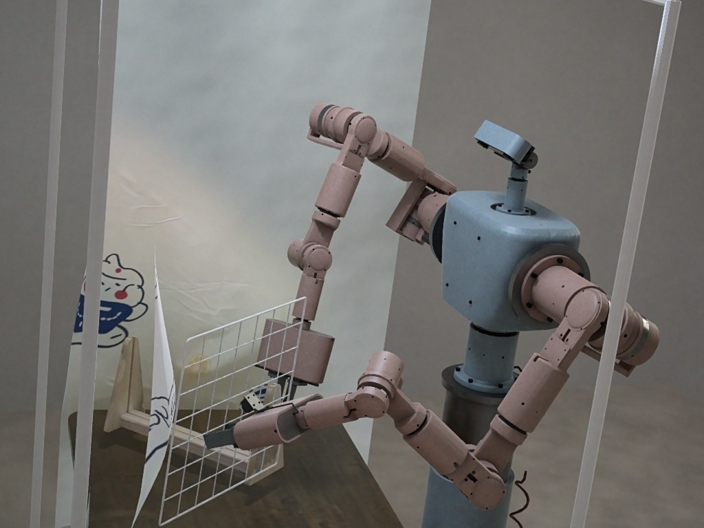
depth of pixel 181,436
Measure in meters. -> 2.72
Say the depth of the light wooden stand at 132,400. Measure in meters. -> 2.81
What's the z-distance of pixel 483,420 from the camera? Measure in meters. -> 2.65
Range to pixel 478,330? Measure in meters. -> 2.71
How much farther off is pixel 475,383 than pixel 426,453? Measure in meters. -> 0.46
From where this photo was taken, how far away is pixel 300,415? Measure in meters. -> 2.20
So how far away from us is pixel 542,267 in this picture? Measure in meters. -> 2.44
